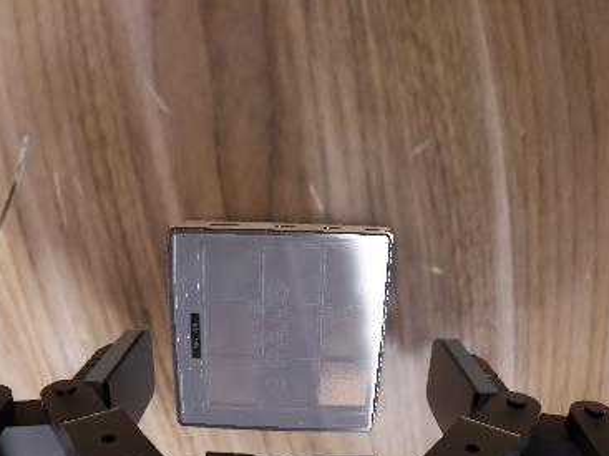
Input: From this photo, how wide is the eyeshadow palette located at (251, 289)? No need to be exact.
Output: About 7 cm across.
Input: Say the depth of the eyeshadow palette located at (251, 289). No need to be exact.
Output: 15 cm from the camera.
